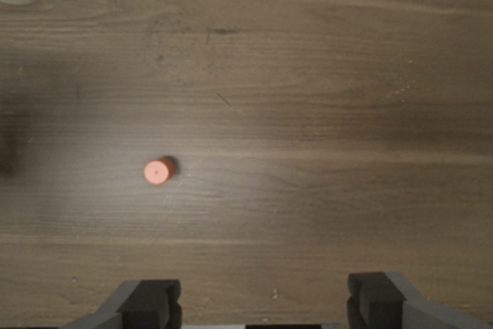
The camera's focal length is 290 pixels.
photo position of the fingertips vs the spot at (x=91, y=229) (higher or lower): lower
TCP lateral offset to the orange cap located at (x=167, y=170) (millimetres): left: 102
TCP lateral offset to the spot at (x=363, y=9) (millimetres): right: 114
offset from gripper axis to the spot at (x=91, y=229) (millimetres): left: 199, then down: 68
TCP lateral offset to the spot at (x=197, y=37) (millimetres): left: 71
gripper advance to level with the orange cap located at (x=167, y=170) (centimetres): 22.9
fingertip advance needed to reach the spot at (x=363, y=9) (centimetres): 25.6
